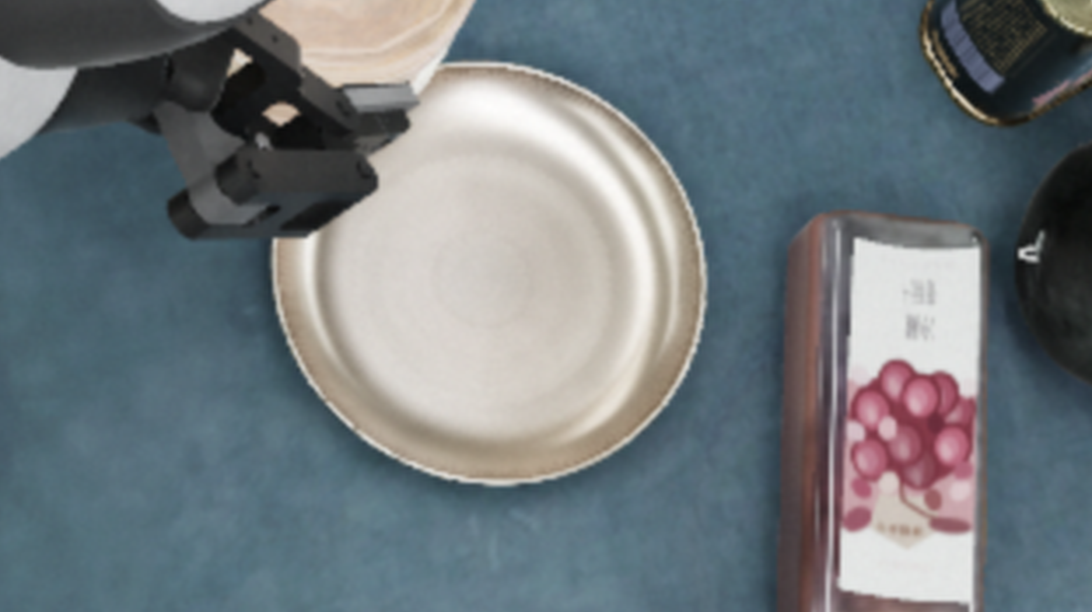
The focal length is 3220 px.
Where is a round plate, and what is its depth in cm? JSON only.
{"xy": [530, 330], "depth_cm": 102.4}
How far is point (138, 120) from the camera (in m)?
0.78
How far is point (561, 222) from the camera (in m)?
1.03
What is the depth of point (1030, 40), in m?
1.00
